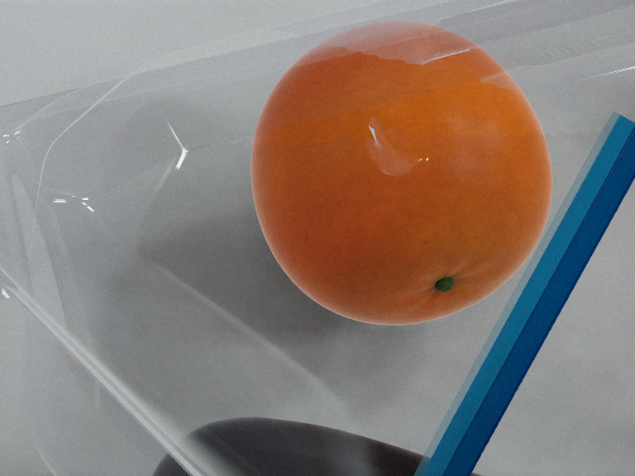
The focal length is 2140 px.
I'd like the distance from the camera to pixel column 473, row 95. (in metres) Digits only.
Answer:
0.52
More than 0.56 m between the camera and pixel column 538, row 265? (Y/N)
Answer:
N
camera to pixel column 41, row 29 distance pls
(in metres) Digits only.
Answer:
0.65
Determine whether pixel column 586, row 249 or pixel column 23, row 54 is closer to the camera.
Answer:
pixel column 586, row 249
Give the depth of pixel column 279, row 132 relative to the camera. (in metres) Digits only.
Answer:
0.53
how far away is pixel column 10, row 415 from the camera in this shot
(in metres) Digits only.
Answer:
0.56
